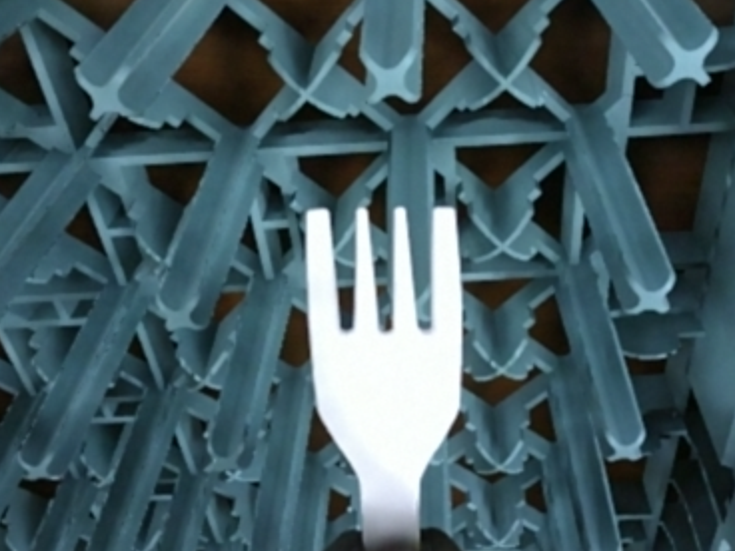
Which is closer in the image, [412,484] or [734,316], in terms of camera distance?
[412,484]

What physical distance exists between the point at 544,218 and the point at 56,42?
167 millimetres

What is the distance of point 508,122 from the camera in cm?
22.4

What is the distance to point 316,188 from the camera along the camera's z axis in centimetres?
24.2

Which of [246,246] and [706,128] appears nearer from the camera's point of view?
[706,128]

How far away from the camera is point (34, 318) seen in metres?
0.275

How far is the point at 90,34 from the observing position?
0.211 meters

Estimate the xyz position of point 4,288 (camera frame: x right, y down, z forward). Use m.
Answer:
(-0.090, 0.003, 0.186)

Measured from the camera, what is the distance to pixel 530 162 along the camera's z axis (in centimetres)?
23.1

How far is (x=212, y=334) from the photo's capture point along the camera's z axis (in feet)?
0.910

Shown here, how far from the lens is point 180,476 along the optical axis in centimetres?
32.0

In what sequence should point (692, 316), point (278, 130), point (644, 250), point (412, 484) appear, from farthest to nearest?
point (692, 316), point (278, 130), point (644, 250), point (412, 484)

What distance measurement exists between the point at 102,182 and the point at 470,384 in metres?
0.166

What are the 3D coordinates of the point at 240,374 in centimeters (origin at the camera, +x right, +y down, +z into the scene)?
(-3.8, 2.9, 22.0)

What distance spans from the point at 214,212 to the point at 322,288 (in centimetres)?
9.6

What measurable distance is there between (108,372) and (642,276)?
16.5 cm

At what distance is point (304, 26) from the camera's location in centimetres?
22.1
